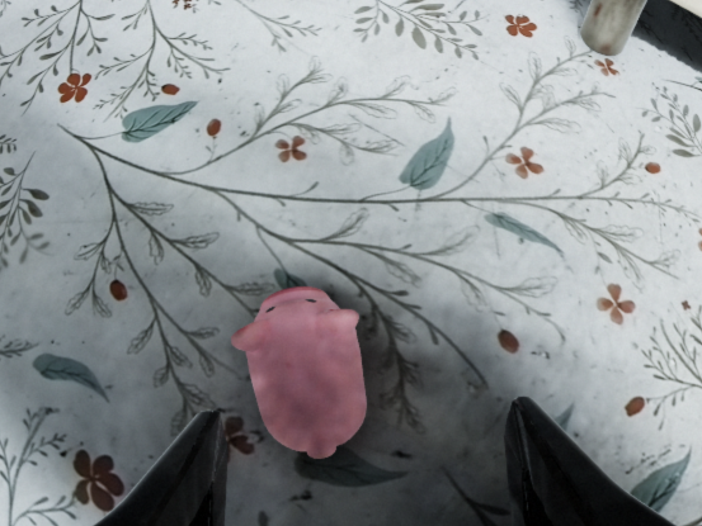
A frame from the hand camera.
Is the gripper going to be short of the pink plastic toy at x=326, y=365 even after moving 0.014 metres in the direction it points?
A: No
B: Yes
B: Yes
Is the gripper going to be short of the point at x=575, y=126 even after moving 0.055 metres in the direction it points?
A: No
B: Yes
B: Yes
For alignment with the point at x=575, y=126, how should the TCP move sideways and vertically in the tool frame?
A: left by 0.088 metres and down by 0.023 metres
B: left by 0.088 metres and up by 0.023 metres
C: right by 0.088 metres and up by 0.023 metres
D: right by 0.088 metres and down by 0.023 metres
C: right by 0.088 metres and up by 0.023 metres
